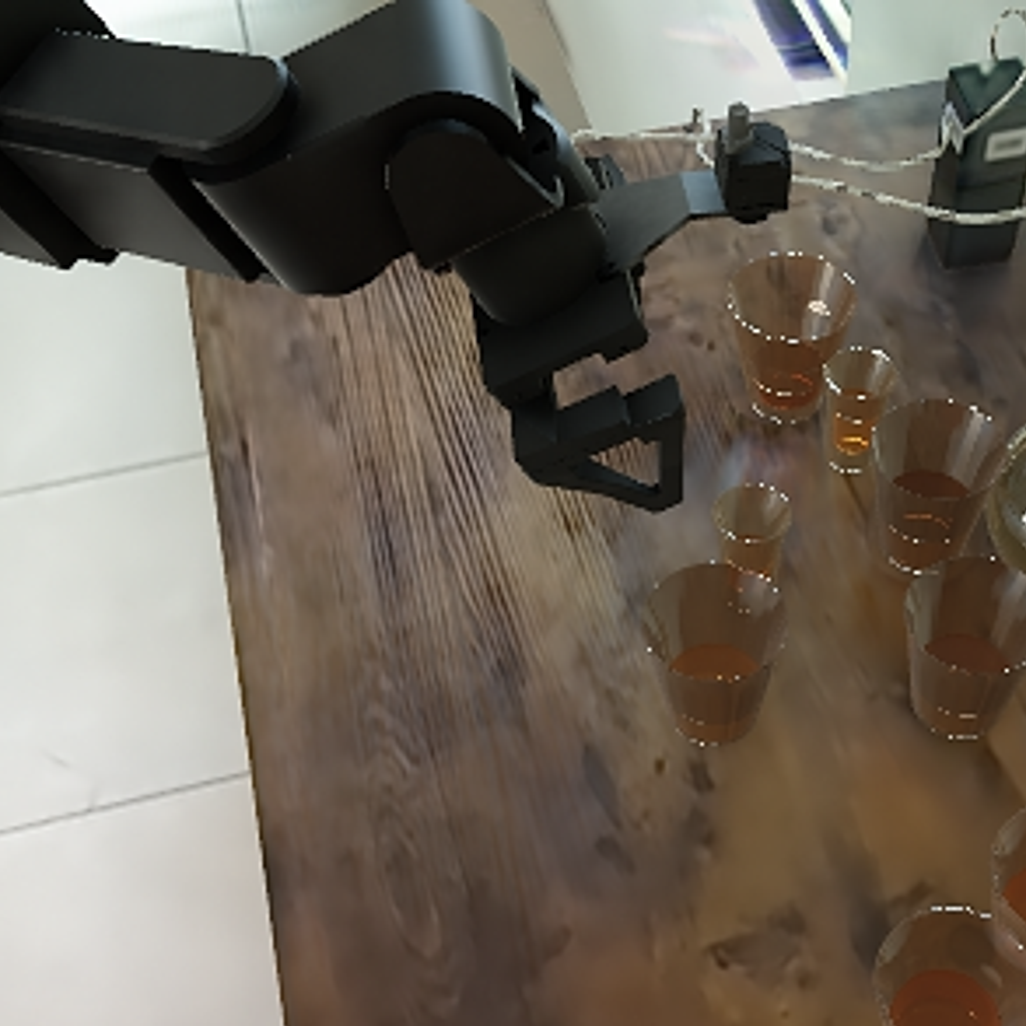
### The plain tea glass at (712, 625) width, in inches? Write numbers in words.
three inches

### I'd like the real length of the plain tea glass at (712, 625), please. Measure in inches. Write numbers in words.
four inches

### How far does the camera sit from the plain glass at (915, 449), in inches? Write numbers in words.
thirty-six inches

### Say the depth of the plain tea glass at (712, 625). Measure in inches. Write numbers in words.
thirty-four inches

